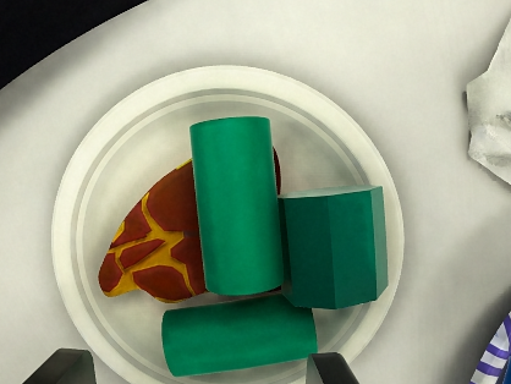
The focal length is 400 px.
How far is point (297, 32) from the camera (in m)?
0.17
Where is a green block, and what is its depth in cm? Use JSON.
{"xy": [336, 220], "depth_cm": 13.1}
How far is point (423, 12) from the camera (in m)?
0.17
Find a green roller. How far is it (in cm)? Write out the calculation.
Location: (226, 187)
Opposite edges: (229, 117), (246, 294)
Size in the image = √((246 − 229)² + (294 − 117)²) = 178 px
Physical size ≈ 5.9 cm
Depth = focal length × physical size / size in the image = 400 × 5.9 / 178 = 13.3 cm
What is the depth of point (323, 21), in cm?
17.0
